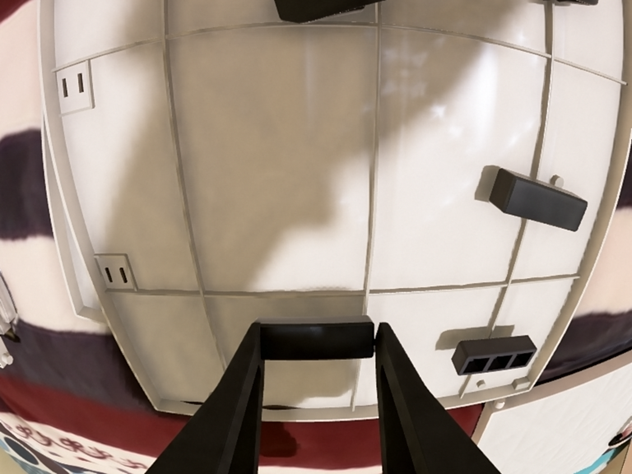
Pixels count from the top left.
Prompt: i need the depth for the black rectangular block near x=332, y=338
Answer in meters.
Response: 0.109 m

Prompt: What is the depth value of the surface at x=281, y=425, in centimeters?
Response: 17.6 cm

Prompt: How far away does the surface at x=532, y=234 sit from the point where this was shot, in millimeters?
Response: 121 mm

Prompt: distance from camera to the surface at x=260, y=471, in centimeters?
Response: 20.5 cm

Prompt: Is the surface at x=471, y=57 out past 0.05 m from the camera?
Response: Yes

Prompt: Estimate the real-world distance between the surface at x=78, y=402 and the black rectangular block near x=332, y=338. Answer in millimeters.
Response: 229 mm

